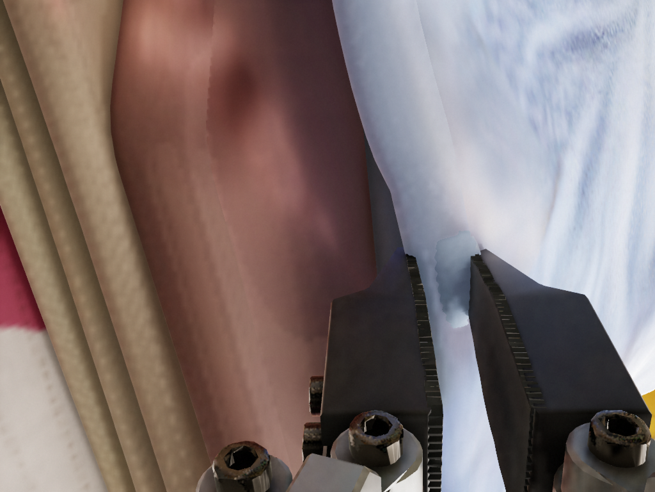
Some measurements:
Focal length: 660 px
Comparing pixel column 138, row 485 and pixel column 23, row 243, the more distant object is pixel column 138, row 485.
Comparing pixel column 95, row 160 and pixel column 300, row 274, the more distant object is pixel column 300, row 274.
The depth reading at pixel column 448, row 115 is 11.4 cm.
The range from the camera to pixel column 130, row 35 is 11.1 cm.
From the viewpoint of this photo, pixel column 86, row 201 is 11.8 cm away.
